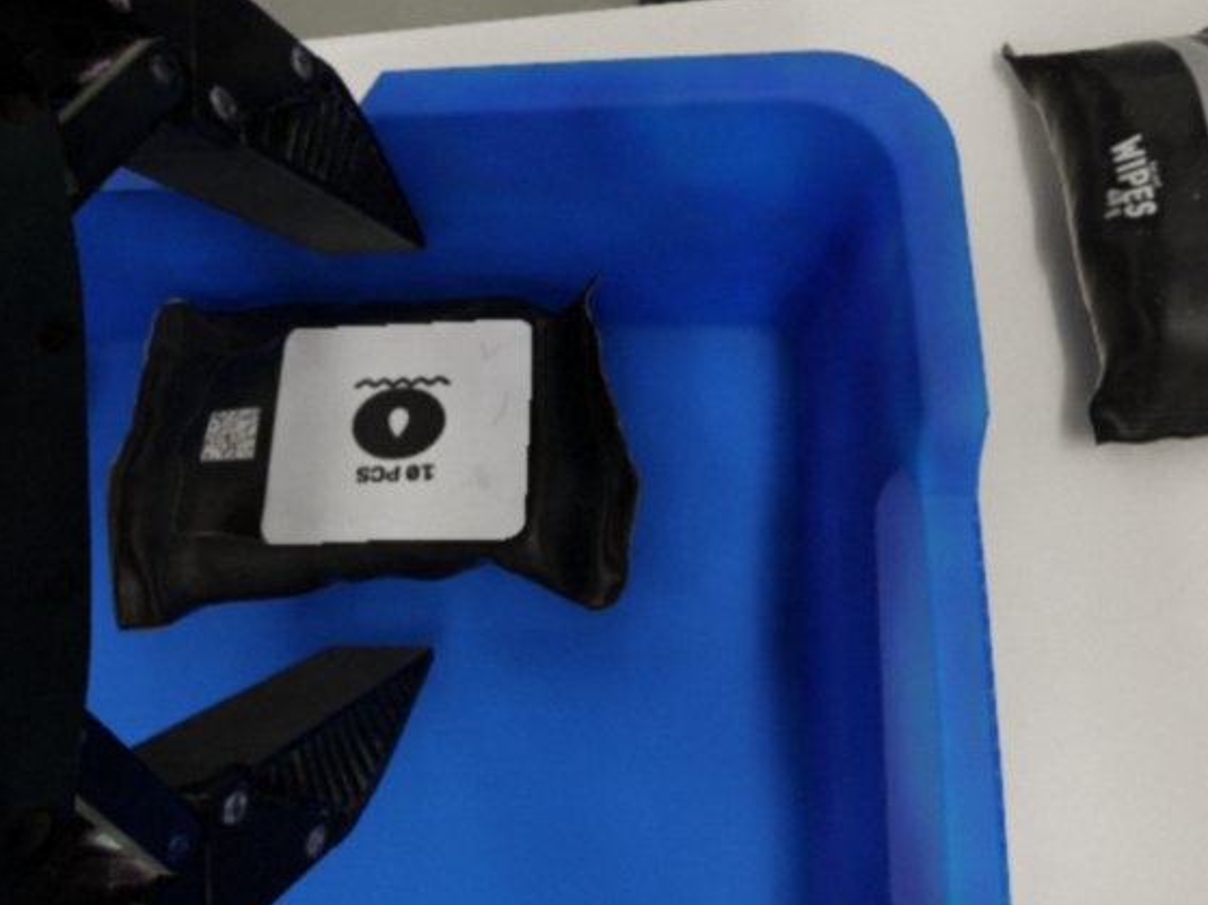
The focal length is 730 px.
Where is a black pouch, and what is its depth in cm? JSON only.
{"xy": [238, 443], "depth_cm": 17.9}
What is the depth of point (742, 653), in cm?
18.9
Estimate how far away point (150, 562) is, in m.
0.180
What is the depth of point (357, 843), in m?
0.188
